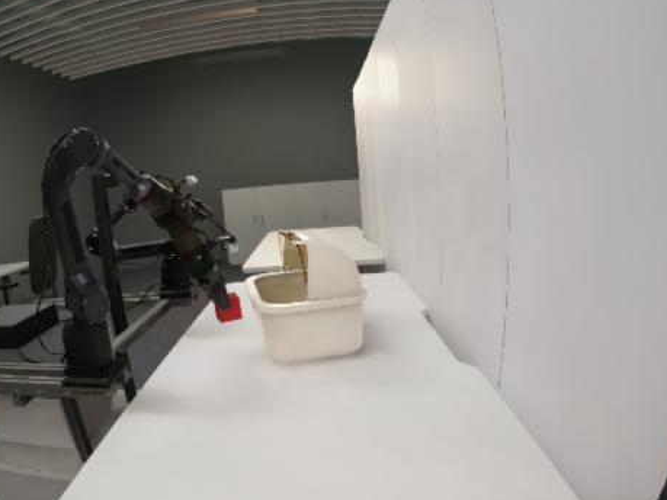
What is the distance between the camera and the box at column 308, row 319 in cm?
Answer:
88.5cm.
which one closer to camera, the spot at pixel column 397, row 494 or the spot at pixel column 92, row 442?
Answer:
The spot at pixel column 397, row 494.
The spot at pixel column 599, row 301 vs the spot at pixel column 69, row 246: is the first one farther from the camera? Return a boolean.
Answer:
False
